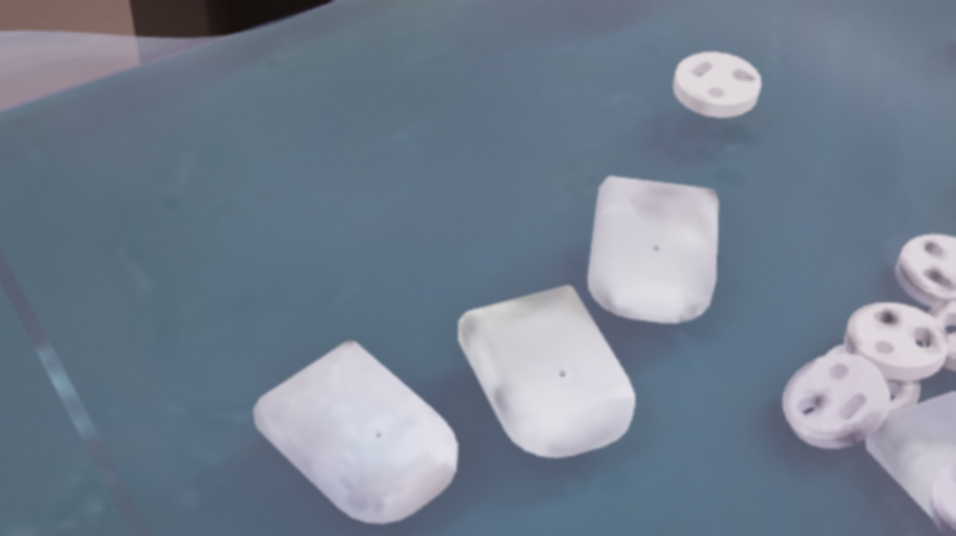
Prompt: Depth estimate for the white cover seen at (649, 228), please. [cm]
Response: Approx. 24.2 cm

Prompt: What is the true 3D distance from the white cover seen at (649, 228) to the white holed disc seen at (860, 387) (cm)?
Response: Approx. 4.6 cm

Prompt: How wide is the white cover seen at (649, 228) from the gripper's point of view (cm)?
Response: Approx. 2.2 cm

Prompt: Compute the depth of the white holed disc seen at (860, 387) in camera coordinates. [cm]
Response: Approx. 22.9 cm

